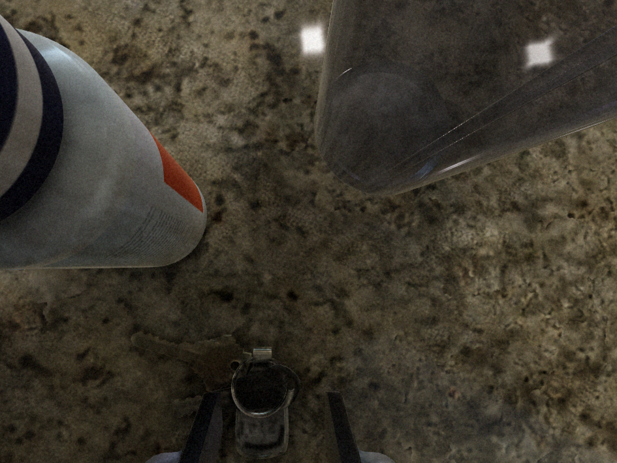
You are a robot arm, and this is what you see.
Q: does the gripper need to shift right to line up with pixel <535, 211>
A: Yes.
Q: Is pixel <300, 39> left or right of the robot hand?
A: Right.
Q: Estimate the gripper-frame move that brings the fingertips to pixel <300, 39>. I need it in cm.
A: 1.3 centimetres to the right, then 17.2 centimetres up, then 6.0 centimetres forward.
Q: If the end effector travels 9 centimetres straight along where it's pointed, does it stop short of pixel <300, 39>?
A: No.
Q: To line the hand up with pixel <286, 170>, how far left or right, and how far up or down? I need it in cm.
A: 0.6 centimetres to the right, then 10.4 centimetres up.
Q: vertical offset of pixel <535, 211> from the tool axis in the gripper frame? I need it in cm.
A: 8.3 centimetres up.
